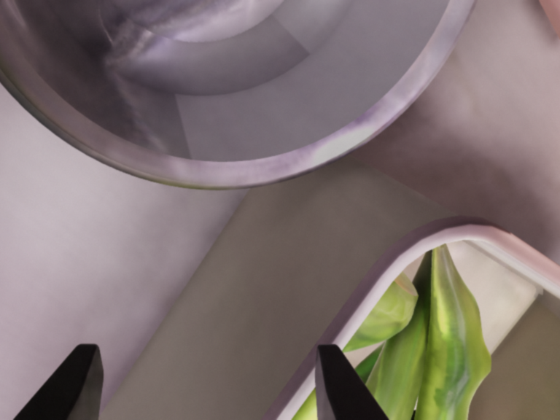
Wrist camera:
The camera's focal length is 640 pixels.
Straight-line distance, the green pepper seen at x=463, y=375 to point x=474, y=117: 13.7 cm.
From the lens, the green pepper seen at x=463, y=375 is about 33.7 cm away.
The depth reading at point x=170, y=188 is 31.0 cm.
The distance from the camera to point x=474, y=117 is 35.2 cm.
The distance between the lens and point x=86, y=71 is 23.7 cm.
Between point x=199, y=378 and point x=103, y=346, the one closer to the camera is point x=199, y=378.
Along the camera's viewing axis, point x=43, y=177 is 28.8 cm out.
